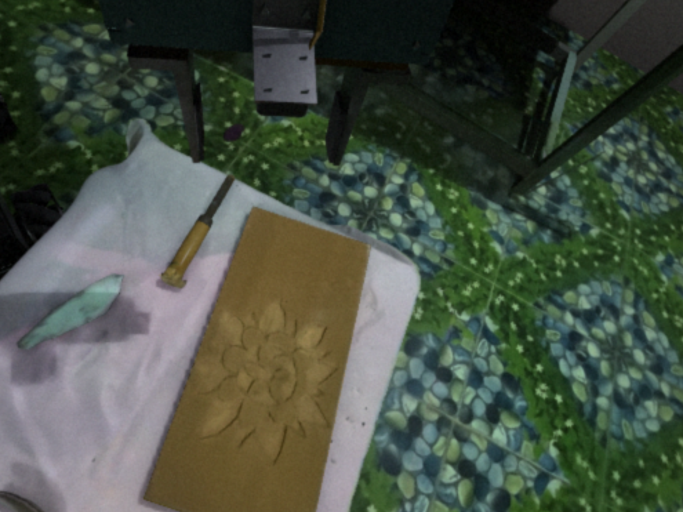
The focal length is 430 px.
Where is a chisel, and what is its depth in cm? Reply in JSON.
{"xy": [180, 262], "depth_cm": 53.0}
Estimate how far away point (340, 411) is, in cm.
52.4
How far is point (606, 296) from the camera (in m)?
1.311
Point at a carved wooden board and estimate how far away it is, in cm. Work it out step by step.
Location: (238, 424)
Opposite edges: (197, 352), (339, 399)
Size in pixels = √((339 - 197)² + (399 - 352)²) = 150 px
Actual size ≈ 17.4 cm
Distance = focal length × actual size / size in pixels = 430 × 17.4 / 150 = 49.9 cm
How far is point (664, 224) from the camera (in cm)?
151.3
